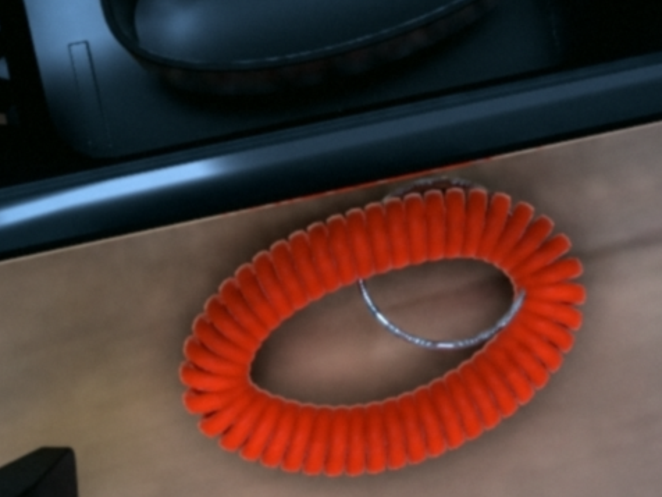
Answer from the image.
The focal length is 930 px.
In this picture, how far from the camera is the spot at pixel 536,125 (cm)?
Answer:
About 8.1 centimetres.
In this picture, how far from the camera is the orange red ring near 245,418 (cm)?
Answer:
About 13.4 centimetres.
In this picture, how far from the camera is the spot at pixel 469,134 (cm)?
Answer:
About 8.1 centimetres.
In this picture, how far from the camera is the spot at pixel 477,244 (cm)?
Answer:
About 13.5 centimetres.
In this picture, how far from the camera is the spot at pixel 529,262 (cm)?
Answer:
About 13.4 centimetres.
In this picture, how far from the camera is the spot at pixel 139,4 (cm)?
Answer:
About 13.9 centimetres.
